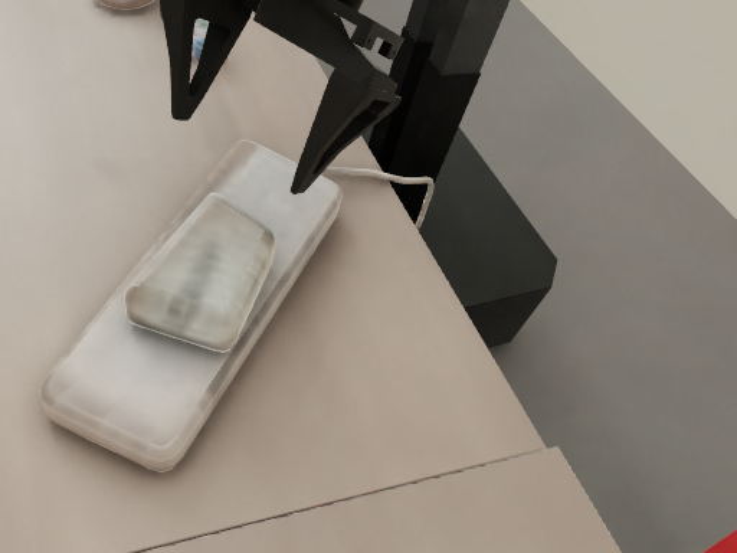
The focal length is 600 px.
1. Camera distance of the white cable at (429, 189)? Measure in centimeters. Leave out the unit.
57.5
2. Camera distance of the spot at (176, 153)? Measure in centimeters. Leave out the unit.
49.0
3. Camera distance of the spot at (495, 110)? Measure in centimeters. Leave out the unit.
207.9
4. Camera distance of the spot at (248, 402)? Measure in centimeters. Leave out the unit.
36.9
5. Camera distance of the spot at (693, 238)? Measure in centimeters. Leave out the unit.
188.2
6. Camera distance of the spot at (557, 118)? Measure in centimeters. Leave out the unit.
214.2
